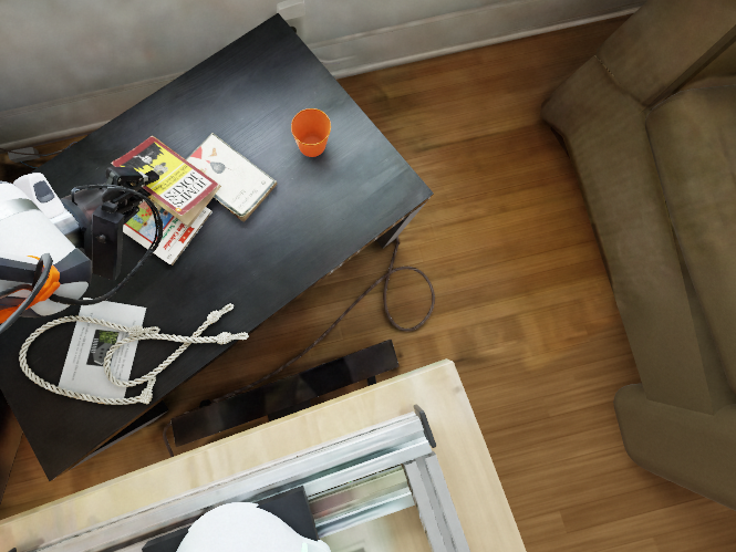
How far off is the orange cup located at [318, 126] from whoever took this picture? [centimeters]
77.7 cm

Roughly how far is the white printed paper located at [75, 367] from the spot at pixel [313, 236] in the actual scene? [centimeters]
51.7 cm

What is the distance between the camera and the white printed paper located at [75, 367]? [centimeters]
70.0 cm

